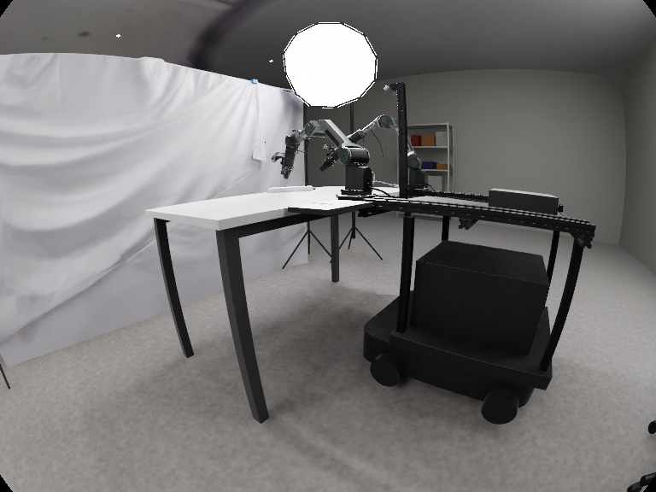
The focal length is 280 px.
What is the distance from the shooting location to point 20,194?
77.3 centimetres

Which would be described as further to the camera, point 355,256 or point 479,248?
point 355,256

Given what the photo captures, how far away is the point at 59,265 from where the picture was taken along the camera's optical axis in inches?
40.20

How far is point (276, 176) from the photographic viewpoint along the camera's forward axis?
2294 millimetres

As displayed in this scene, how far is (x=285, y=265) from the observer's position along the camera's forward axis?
249.8 cm

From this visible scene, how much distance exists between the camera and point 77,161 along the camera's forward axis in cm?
102.4

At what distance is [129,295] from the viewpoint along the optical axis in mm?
1424

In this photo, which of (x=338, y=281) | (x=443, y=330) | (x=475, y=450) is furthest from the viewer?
(x=338, y=281)

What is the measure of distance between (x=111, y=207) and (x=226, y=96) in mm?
1147

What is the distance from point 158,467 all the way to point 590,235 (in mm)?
1443

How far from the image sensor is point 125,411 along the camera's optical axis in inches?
30.60

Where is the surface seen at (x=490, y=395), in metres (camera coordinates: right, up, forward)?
(0.582, -0.536, 0.765)

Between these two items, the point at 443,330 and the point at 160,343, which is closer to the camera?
the point at 443,330

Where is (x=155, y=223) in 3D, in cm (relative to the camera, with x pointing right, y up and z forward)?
(-75.1, 9.8, 103.3)

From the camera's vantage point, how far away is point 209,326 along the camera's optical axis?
4.956 ft

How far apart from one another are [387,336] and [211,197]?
1.504 meters

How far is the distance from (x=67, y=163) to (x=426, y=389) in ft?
6.933

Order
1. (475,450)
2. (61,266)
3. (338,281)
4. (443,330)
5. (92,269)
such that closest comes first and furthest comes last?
(475,450) < (443,330) < (61,266) < (92,269) < (338,281)

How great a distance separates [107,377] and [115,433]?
406 millimetres

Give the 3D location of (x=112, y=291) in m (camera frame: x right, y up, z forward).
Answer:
(-1.338, -0.283, 1.329)

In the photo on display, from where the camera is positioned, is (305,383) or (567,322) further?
(567,322)

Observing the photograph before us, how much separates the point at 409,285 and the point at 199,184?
4.944 ft

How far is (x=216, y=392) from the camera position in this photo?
988 mm
